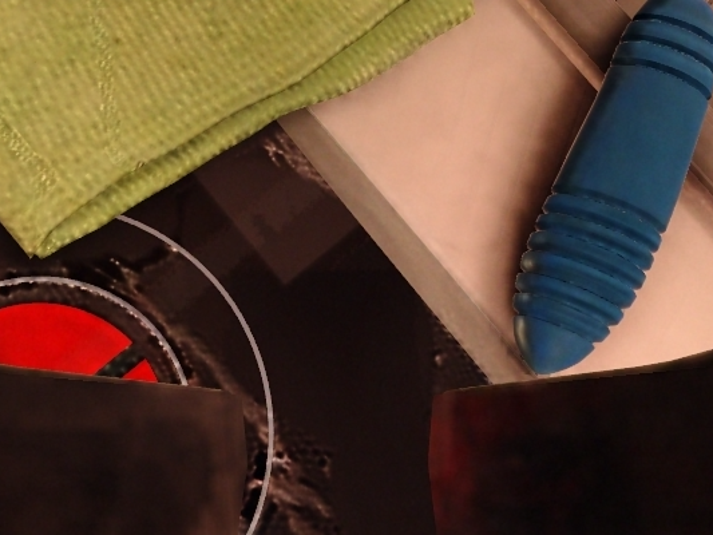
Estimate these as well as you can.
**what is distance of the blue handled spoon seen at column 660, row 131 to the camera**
Depth: 14.4 cm.

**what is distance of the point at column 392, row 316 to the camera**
Depth: 15.3 cm.

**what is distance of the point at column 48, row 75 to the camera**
Depth: 14.8 cm.

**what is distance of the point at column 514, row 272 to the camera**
Depth: 15.9 cm.

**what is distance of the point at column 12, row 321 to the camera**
Depth: 15.0 cm.

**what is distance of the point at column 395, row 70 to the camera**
Depth: 16.2 cm.

